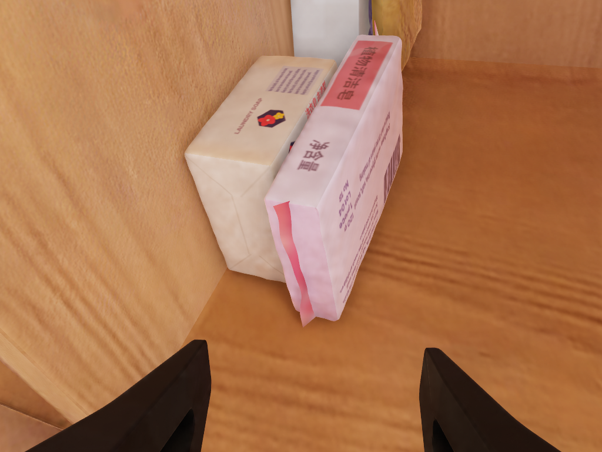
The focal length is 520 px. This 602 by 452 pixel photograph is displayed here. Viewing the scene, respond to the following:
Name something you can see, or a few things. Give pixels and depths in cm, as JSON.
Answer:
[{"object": "pink soap packet", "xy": [334, 211], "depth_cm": 18.1}]

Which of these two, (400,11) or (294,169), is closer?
(294,169)

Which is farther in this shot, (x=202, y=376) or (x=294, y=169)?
(x=294, y=169)

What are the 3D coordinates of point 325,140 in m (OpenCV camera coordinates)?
(0.009, -0.030, 0.185)

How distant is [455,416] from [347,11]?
0.678ft

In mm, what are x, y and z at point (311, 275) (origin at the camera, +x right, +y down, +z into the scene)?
(4, 18, 194)

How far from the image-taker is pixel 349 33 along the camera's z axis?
25.1 cm

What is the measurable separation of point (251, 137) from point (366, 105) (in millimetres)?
45

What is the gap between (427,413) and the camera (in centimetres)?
10.8

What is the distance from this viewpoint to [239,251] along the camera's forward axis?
225 mm

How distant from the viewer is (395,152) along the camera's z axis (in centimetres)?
25.2

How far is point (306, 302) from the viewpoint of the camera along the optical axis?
0.685 feet

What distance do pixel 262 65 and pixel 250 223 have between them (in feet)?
0.233

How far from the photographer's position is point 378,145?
21.7cm

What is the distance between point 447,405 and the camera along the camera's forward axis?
0.297 ft

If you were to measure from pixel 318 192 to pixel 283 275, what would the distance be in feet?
0.221

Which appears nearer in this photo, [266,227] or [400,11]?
[266,227]

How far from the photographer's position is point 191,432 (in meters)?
0.104
